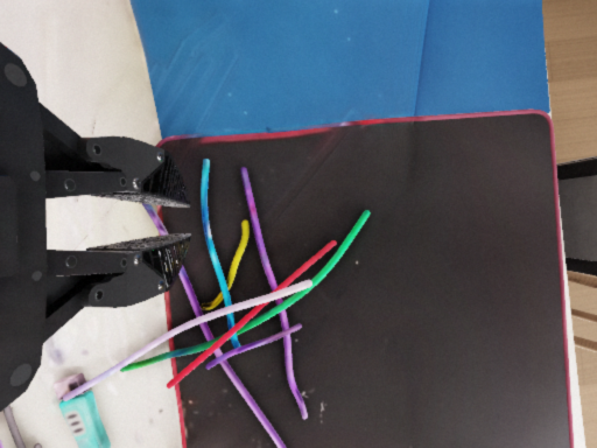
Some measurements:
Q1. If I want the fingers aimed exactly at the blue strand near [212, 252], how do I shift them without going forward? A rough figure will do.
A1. Roughly 0.00 m to the right and 0.03 m down.

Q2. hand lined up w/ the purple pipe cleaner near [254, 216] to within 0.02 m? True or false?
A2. False.

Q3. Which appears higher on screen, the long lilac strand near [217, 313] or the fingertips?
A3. In the image, the fingertips appear higher than the long lilac strand near [217, 313].

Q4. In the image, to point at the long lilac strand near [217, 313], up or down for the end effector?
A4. The gripper should go down.

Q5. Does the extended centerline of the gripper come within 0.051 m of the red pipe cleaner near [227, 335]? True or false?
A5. False.

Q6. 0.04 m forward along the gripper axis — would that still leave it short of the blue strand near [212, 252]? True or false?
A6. True.

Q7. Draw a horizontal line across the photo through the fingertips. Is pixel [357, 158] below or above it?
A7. In the photo, pixel [357, 158] is above the fingertips.

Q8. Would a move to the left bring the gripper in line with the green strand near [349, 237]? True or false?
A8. False.

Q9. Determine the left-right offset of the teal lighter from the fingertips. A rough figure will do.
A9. I'd say 0.12 m to the left.

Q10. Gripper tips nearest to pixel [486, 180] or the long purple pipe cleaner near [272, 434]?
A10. It would be the long purple pipe cleaner near [272, 434].

